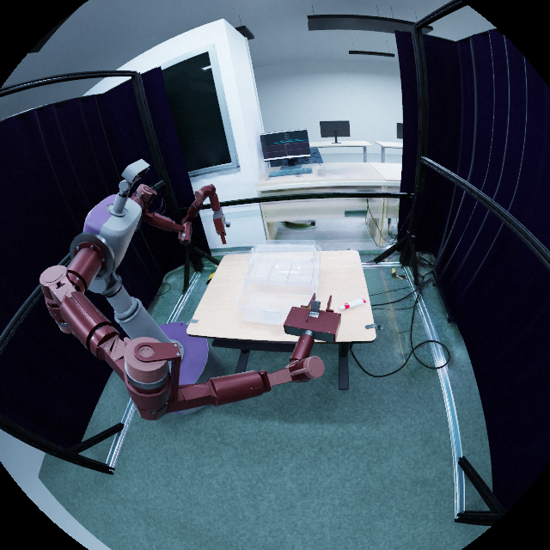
[request] The clear plastic organizer box at column 283, row 278 vs point column 69, row 246: is the first one farther from the camera? (Y/N)
[reply] N.
[request] Is point column 32, row 237 or point column 461, row 229 the nearer one?
[reply] Point column 32, row 237.
[request] Which one is less deep in the scene, point column 299, row 480 or point column 285, row 455?
[reply] Point column 299, row 480.
[request] What's the z-distance of point column 147, row 111 from the camera?
[reply] 128.7 centimetres.
[request] I'd like the distance from the camera to point column 418, row 321.
[reply] 144.8 centimetres.
[request] Roughly how far is point column 461, row 229 from the clear plastic organizer box at column 283, row 278 in the actual scene?
[reply] 145.5 centimetres.
